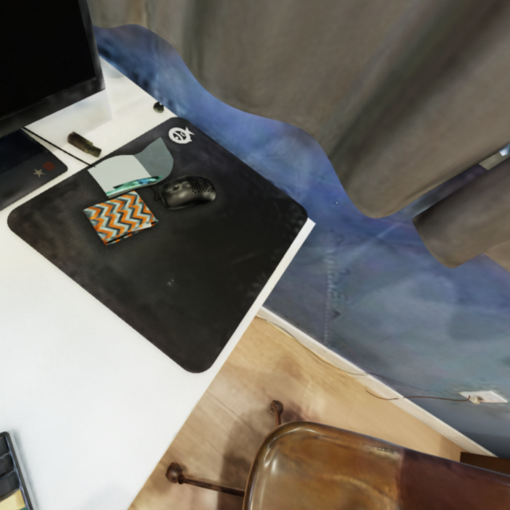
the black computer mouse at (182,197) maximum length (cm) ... 11.3
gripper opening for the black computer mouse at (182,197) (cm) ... 6.0
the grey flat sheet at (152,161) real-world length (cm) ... 14.8
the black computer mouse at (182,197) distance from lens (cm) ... 51.6
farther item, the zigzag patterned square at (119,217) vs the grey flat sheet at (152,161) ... grey flat sheet
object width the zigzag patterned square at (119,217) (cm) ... 9.8
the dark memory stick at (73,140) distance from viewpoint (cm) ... 51.7
